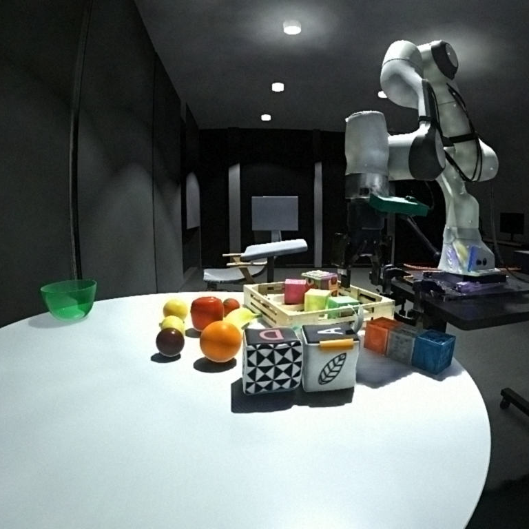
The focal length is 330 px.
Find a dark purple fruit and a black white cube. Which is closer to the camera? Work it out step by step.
Dark purple fruit: at (171, 339), depth ~ 54.1 cm
Black white cube: at (268, 372), depth ~ 40.7 cm
Compare the depths: 40.7 < 54.1
Closer: black white cube
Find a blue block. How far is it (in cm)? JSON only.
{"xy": [434, 348], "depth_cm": 44.2}
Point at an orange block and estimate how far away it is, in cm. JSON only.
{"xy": [372, 328], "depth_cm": 55.5}
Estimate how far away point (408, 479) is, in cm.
24.0
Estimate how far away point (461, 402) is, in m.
0.349
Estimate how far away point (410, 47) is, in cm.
60.1
